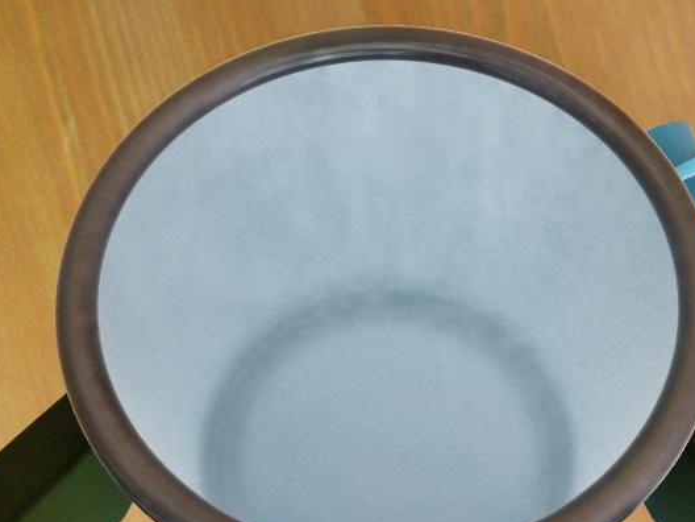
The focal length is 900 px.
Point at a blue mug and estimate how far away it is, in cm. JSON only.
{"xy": [407, 237], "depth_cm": 18.7}
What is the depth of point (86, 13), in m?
0.242
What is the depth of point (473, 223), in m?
0.176
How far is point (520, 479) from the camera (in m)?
0.186
